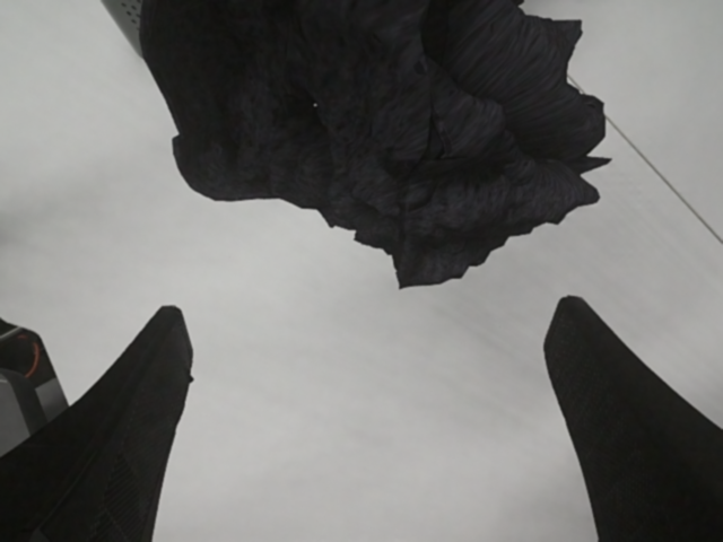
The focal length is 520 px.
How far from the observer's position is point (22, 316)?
1.562 ft

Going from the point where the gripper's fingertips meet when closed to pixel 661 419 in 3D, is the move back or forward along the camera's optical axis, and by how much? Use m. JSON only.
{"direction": "back", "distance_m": 0.042}

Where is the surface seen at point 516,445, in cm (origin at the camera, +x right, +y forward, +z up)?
(12.8, 42.7, -14.3)

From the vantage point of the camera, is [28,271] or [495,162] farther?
[28,271]

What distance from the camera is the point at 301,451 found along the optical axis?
431 millimetres

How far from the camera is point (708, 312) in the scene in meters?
0.457

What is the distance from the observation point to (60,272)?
19.25 inches

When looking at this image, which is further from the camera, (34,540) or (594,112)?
(594,112)

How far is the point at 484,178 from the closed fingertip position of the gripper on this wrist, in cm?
5.9

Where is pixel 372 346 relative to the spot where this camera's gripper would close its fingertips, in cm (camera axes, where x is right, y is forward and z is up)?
(0.6, 31.4, -5.2)

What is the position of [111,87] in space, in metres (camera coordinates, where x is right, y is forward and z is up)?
(-0.268, 0.556, 0.196)

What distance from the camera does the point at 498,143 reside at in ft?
0.495

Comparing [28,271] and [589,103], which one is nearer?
[589,103]

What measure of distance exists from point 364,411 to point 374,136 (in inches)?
12.67

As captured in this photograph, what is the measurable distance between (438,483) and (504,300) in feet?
0.545

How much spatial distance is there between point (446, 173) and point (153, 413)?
105 mm

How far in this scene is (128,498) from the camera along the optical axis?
108 mm

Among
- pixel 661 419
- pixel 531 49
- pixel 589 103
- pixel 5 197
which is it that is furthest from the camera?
pixel 5 197

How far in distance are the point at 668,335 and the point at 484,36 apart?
0.394 metres

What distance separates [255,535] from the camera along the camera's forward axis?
0.411 metres

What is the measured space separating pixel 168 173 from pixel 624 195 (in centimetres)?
44.5

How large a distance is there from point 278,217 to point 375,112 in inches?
13.90

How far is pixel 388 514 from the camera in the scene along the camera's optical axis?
413 millimetres

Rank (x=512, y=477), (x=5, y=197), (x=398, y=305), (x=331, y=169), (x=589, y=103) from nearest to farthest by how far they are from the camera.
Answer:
1. (x=589, y=103)
2. (x=331, y=169)
3. (x=512, y=477)
4. (x=398, y=305)
5. (x=5, y=197)

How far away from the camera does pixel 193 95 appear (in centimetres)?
20.6

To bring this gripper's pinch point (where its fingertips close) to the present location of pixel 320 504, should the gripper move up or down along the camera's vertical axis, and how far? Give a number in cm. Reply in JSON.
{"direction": "down", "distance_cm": 17.3}

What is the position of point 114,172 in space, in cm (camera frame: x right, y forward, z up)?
(-24.8, 52.2, 9.9)
